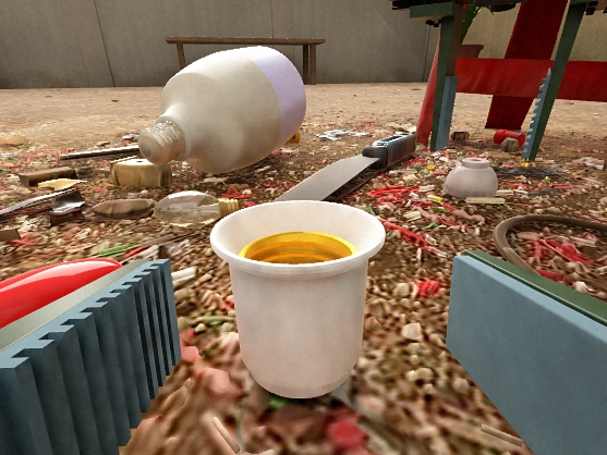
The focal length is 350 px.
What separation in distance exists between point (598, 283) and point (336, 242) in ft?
0.392

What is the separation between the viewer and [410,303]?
0.127m

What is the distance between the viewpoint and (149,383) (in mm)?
66

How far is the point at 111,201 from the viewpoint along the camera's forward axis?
8.66 inches

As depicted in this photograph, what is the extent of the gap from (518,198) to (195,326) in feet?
0.741

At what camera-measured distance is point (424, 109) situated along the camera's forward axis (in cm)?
43.1

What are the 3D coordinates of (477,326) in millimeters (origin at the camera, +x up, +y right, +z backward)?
(-19, 34, -67)

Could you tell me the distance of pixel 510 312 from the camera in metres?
0.056

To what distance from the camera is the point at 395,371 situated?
0.097 metres

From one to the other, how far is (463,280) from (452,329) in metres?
0.013

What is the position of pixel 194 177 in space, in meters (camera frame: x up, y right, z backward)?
(0.040, -0.092, -0.307)

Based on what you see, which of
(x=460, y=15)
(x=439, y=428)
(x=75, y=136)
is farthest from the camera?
(x=75, y=136)

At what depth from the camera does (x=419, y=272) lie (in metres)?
0.148

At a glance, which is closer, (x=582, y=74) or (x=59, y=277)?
(x=59, y=277)

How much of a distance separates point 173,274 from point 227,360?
0.190ft

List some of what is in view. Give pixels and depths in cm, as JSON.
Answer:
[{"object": "knife", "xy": [325, 180], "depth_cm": 26.2}, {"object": "brown stone", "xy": [118, 206], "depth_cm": 21.5}, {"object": "small clear glass bulb", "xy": [180, 207], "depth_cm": 18.9}, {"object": "large white light bulb", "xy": [239, 118], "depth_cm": 27.8}]

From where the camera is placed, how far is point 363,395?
0.089 meters

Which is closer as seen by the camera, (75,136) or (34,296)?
(34,296)
